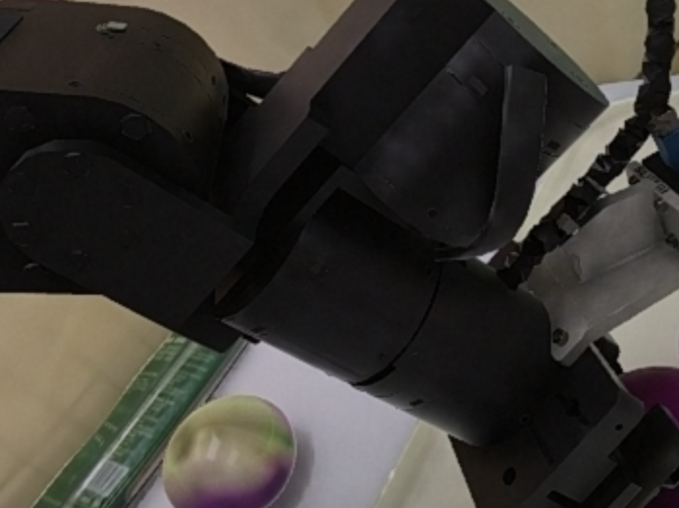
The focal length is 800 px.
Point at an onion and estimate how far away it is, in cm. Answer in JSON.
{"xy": [216, 452], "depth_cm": 46.3}
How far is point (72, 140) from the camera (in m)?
0.186
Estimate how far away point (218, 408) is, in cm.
48.9
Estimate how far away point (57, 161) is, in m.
0.183
